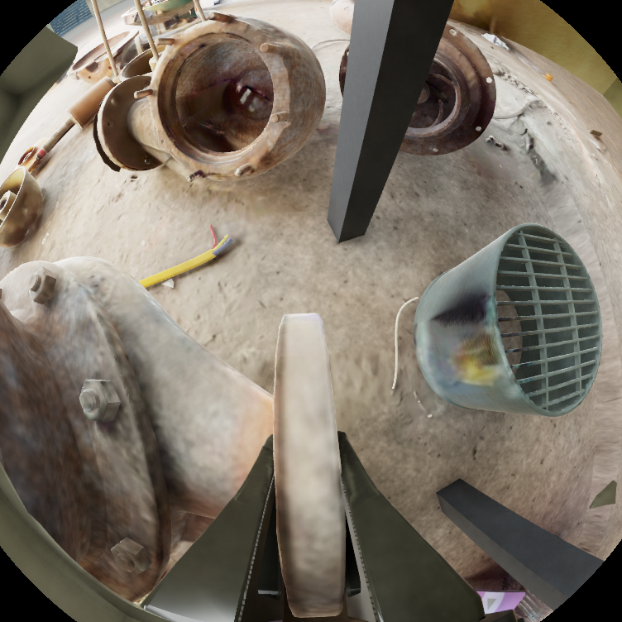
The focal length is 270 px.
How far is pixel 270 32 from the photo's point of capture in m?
0.18

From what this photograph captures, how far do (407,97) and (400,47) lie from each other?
0.05 m

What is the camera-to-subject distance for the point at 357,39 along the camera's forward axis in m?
0.12

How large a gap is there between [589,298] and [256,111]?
1.951 feet

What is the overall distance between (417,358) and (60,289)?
393 millimetres

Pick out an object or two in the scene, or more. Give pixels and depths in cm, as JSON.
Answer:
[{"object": "rusty pump casing", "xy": [221, 127], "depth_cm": 39.4}, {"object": "grey-green slatted cylinder", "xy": [531, 255], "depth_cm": 27.5}, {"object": "yellow cable", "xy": [160, 276], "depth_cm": 36.7}, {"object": "brown metal bowl", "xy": [24, 210], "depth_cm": 34.4}]

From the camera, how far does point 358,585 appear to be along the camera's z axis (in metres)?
0.05

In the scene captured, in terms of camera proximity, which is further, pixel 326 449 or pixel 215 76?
pixel 215 76

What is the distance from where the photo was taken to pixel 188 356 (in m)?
0.14

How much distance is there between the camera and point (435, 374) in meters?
0.32

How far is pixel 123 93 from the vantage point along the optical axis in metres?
0.26

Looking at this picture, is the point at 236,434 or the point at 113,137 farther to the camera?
the point at 113,137

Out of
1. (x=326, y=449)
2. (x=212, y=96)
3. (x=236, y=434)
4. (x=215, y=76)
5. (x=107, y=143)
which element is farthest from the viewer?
(x=212, y=96)

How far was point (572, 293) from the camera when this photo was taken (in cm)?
24.0

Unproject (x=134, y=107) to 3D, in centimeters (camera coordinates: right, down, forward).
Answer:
(-29.7, -34.5, 28.7)

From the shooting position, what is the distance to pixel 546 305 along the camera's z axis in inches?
11.73

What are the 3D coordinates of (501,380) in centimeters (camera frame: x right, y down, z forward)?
(17.4, 6.3, 19.5)

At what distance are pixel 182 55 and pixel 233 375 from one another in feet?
1.34
